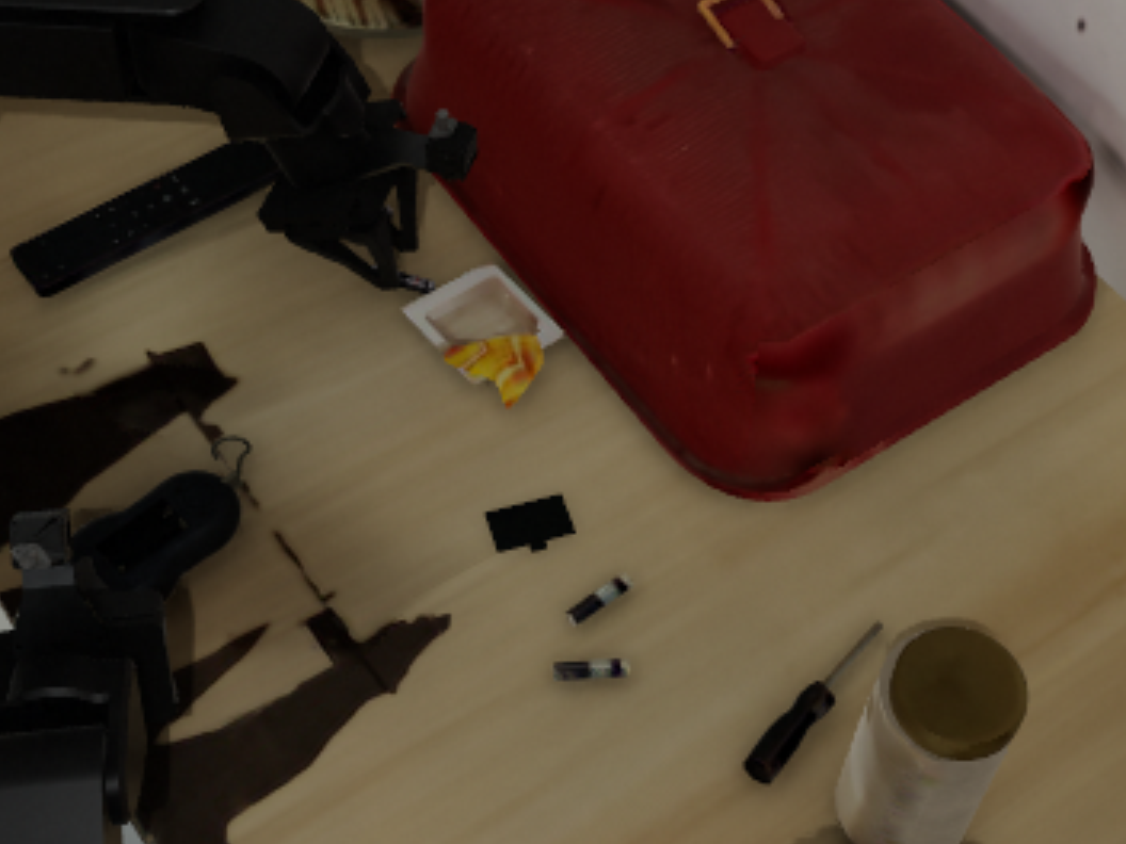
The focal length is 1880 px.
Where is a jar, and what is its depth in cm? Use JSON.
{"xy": [894, 797], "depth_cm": 95.6}
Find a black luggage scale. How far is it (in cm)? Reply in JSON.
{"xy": [203, 509], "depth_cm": 109.8}
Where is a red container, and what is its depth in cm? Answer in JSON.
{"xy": [657, 119], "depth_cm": 115.1}
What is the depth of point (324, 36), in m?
1.12
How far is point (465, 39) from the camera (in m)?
1.22
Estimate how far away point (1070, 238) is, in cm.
120.0
